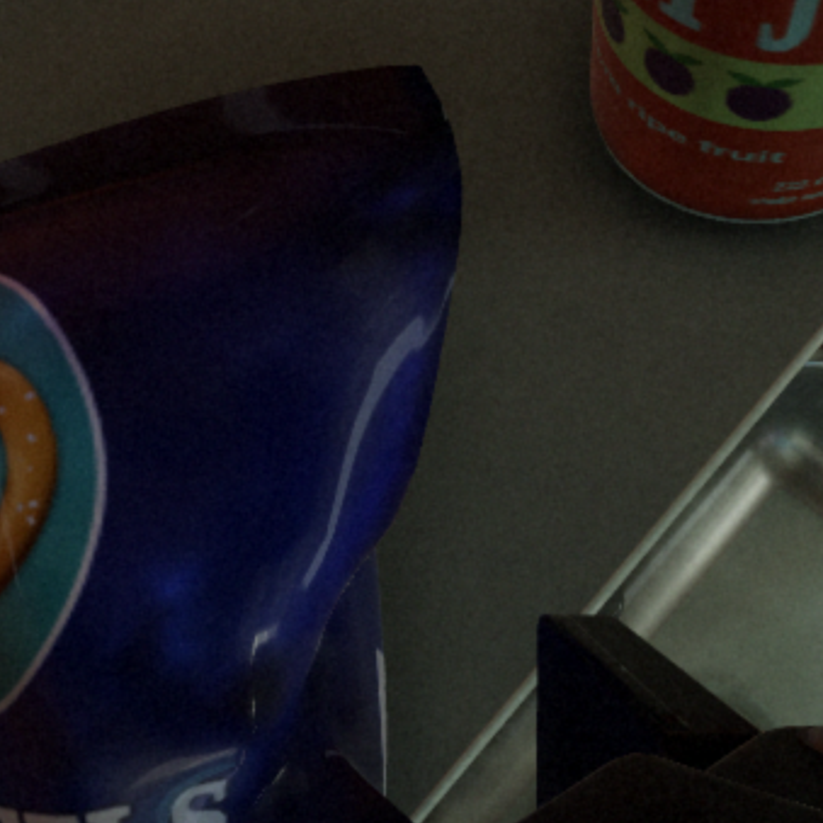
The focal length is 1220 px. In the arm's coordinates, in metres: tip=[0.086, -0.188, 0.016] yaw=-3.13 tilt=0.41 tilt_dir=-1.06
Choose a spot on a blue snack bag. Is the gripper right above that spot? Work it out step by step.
Blue snack bag: at (166, 372)
Where the gripper would land: (154, 689)
Error right in the image ≈ 0.002 m
Error up in the image ≈ 0.038 m
Image right, in the arm's axes = (cos(yaw), sin(yaw)) = (cos(-3.13), sin(-3.13)) = (-1.000, -0.012)
Image up, in the arm's axes = (-sin(yaw), cos(yaw)) = (0.012, -1.000)
Move = error right · image right + error up · image up = 0.002 · (-1.000, -0.012) + 0.038 · (0.012, -1.000) = (-0.002, -0.038) m
New position = tip + move = (0.086, -0.188) + (-0.002, -0.038) = (0.084, -0.226) m
Distance to move = √((-0.002)² + (-0.038)²) = 0.038 m
Lined up (within 0.02 m)? 0.038 ≥ 0.02, so no
